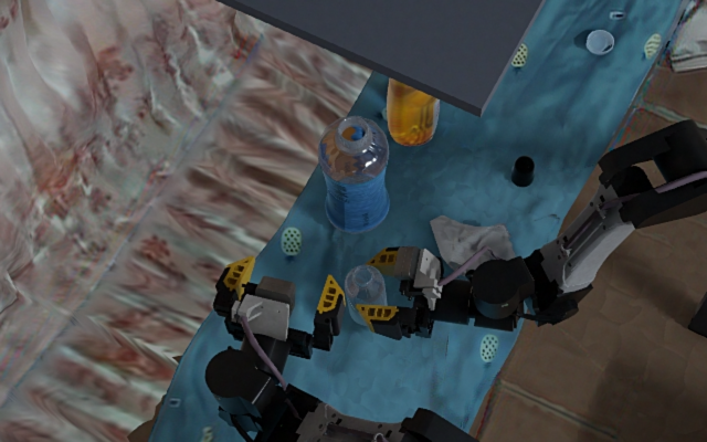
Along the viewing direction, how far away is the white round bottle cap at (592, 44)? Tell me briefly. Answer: Maybe 1.84 meters.
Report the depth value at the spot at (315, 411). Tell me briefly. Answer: 1.37 meters or so.
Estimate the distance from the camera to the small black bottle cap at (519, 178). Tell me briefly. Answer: Approximately 1.73 meters.
